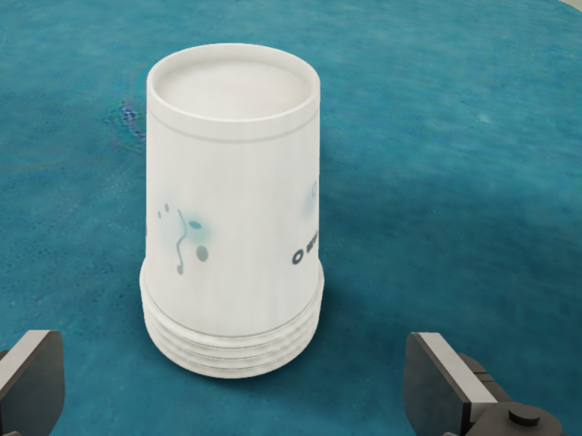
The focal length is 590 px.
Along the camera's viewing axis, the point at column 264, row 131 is sixteen centimetres out.
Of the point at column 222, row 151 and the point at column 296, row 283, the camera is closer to the point at column 222, row 151.
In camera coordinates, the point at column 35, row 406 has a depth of twelve centimetres.
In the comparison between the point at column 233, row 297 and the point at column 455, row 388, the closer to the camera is the point at column 455, row 388.
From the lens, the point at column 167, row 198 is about eighteen centimetres away.
